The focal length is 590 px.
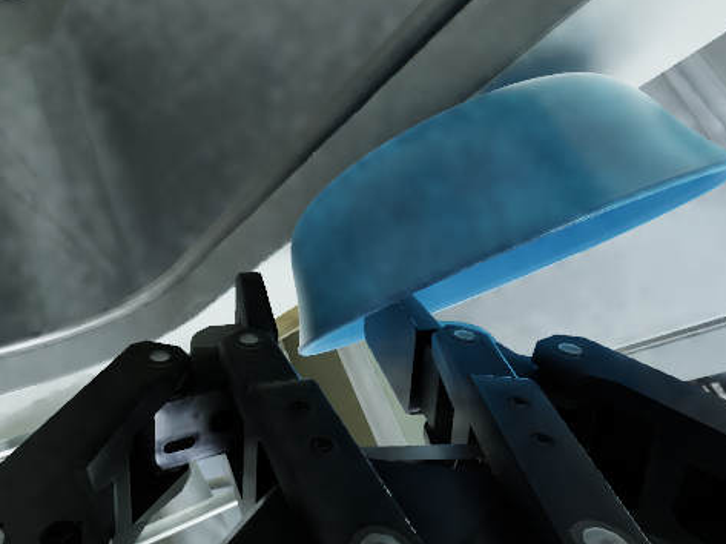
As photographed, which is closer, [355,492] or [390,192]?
[355,492]

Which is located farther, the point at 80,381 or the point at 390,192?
the point at 80,381

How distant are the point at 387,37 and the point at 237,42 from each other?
2.66 inches

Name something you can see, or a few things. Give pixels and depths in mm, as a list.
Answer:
- blue bowl (521, 165): 129 mm

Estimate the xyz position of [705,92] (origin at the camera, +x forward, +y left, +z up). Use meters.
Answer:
(1.072, -0.510, 0.294)

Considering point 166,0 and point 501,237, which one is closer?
point 501,237

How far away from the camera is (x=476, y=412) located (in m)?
0.104

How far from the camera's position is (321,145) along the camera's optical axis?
0.196 m

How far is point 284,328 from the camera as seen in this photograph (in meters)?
0.946

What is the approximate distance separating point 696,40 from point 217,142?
0.503 ft

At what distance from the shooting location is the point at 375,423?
1587 millimetres

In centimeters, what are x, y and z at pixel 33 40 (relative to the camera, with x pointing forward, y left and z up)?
(30.1, 19.6, 13.8)

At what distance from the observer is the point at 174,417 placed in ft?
0.358

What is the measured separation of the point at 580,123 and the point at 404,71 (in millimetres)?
51

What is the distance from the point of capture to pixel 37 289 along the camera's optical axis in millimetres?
281

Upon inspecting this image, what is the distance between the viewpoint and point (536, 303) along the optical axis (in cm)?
134.9

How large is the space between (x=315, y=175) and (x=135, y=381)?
0.366 feet

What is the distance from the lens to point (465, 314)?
1.471 meters
